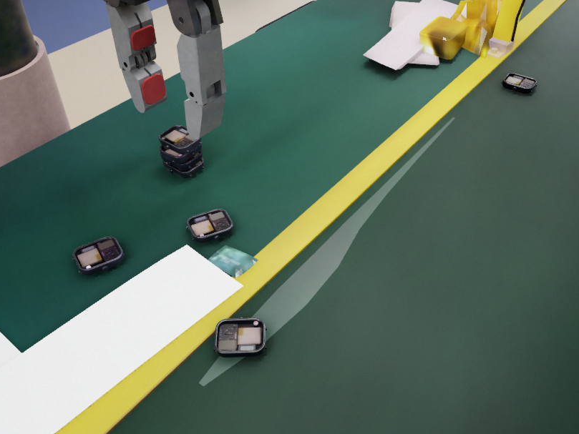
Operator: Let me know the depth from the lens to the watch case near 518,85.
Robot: approx. 32.9 inches
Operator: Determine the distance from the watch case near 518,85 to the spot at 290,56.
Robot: approx. 14.0 inches
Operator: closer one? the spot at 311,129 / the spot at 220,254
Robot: the spot at 220,254
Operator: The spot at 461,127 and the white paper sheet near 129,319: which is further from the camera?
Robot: the spot at 461,127
